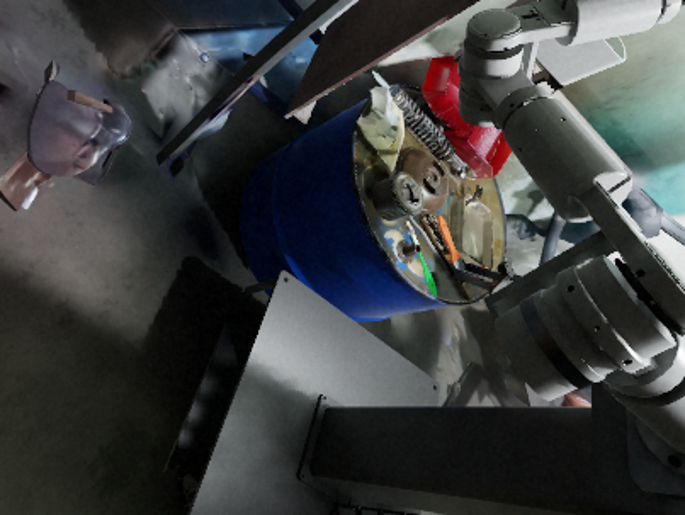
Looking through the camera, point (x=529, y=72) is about 70cm away.
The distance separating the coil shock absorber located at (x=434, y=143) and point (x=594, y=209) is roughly 91cm.
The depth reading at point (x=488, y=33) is 64cm.
